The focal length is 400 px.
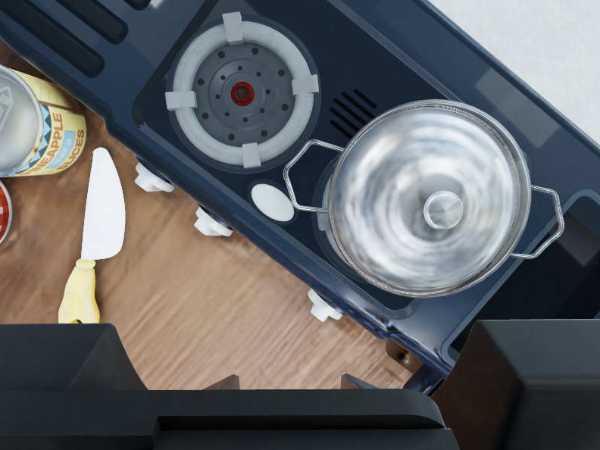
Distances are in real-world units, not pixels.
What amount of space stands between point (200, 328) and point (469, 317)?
0.181m

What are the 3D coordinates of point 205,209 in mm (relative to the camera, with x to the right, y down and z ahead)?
(-58, -10, 240)

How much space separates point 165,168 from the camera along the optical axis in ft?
0.751

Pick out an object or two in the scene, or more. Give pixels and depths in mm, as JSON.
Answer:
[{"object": "silver pot lid", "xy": [439, 178], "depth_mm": 181}, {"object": "white oval disc", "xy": [270, 201], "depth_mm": 232}, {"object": "toy knife", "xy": [101, 218], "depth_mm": 267}]

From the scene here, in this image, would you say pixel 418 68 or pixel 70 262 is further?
pixel 70 262

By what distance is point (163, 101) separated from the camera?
0.735 ft

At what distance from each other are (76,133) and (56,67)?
45 mm

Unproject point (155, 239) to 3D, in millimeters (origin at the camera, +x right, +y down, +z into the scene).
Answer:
(-103, 10, 277)

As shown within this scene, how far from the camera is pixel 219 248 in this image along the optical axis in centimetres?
28.0

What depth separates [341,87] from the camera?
0.745 feet

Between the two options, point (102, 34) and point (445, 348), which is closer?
point (102, 34)

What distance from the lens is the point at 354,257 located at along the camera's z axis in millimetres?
195

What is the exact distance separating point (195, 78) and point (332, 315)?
0.553 feet

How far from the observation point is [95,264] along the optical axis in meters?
0.272

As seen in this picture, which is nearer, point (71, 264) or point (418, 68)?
point (418, 68)

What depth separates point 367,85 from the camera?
22.8 centimetres

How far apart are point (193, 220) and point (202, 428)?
246 mm

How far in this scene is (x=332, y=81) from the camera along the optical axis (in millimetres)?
226
